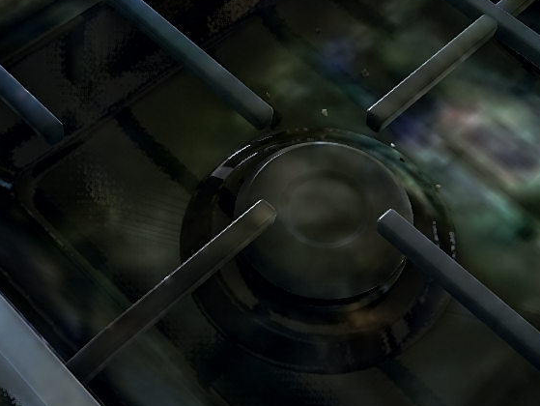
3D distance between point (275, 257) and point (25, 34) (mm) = 143
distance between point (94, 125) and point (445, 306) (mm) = 169
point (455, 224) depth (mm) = 342
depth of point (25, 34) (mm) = 343
